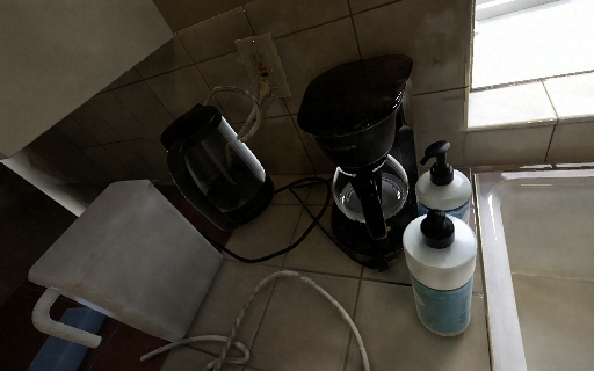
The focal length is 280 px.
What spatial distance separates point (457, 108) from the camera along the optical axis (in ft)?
1.465

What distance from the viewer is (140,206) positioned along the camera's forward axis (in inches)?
16.68

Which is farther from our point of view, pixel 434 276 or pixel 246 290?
pixel 246 290

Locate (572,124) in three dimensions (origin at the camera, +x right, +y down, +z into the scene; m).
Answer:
(0.402, -0.089, 0.412)

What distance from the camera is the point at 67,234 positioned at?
0.406 m

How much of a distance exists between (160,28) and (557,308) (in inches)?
34.82

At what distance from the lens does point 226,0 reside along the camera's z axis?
0.436 metres

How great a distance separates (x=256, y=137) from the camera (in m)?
0.636

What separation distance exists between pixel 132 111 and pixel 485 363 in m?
0.830

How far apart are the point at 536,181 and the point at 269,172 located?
0.525 metres

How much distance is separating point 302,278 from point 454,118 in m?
0.353

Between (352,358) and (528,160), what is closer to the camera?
(352,358)

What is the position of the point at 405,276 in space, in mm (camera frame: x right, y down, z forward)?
(163, 137, 425)

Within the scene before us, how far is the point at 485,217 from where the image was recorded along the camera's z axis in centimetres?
44.3

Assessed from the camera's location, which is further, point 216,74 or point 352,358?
point 216,74

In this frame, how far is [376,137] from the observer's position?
33.6 centimetres

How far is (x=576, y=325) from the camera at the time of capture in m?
0.508
